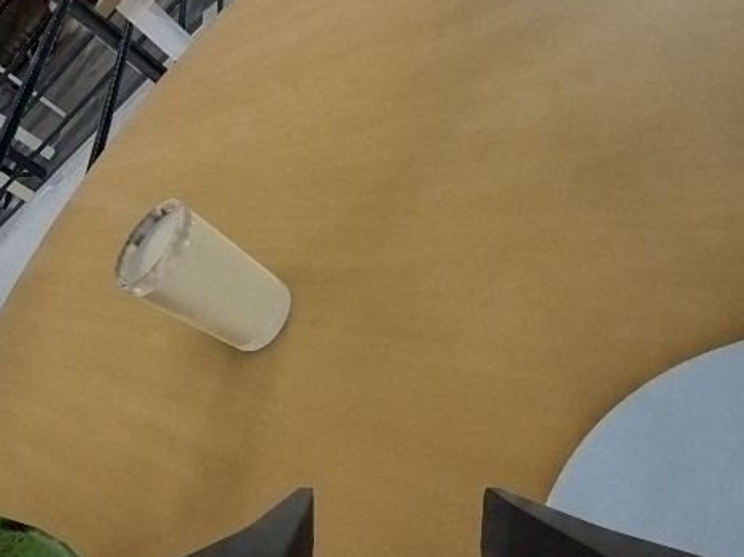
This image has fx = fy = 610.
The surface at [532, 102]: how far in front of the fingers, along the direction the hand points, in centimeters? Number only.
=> 22.2
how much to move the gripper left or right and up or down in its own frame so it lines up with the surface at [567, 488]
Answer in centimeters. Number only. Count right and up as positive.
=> [6.1, -3.5]
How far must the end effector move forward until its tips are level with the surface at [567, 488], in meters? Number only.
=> 0.069
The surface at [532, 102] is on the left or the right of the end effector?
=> right
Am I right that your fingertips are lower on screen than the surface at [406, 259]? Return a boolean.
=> True
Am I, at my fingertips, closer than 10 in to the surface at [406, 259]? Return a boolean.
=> True
